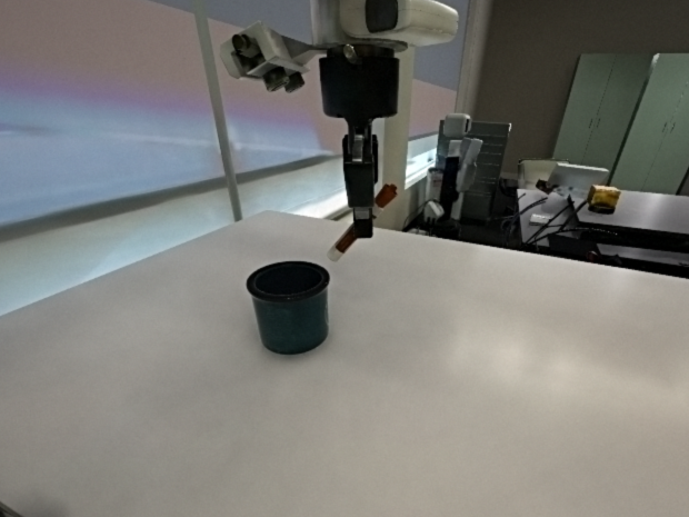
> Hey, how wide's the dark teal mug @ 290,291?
93 millimetres
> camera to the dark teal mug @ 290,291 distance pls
471 millimetres
